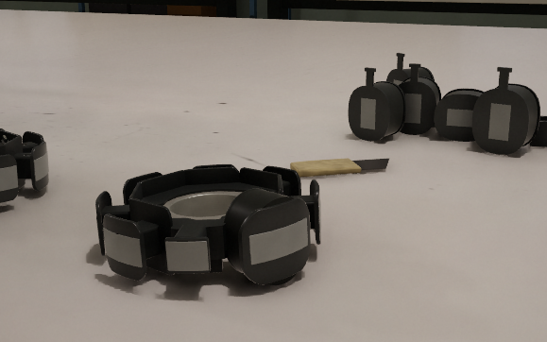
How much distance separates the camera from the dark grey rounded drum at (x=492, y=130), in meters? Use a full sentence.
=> From the lens, the dark grey rounded drum at (x=492, y=130) is about 0.421 metres away.
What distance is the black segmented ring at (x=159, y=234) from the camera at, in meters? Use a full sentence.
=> The distance from the camera to the black segmented ring at (x=159, y=234) is 0.261 metres.
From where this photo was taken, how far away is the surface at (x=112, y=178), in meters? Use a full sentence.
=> The surface at (x=112, y=178) lies at roughly 0.388 metres from the camera.
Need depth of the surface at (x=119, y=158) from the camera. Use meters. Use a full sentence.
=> In camera coordinates, the surface at (x=119, y=158) has a depth of 0.425 metres.
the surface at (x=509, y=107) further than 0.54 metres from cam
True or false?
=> False
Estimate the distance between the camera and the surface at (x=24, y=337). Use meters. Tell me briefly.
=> The surface at (x=24, y=337) sits 0.226 metres from the camera.
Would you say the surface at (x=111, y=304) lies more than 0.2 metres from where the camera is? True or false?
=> True
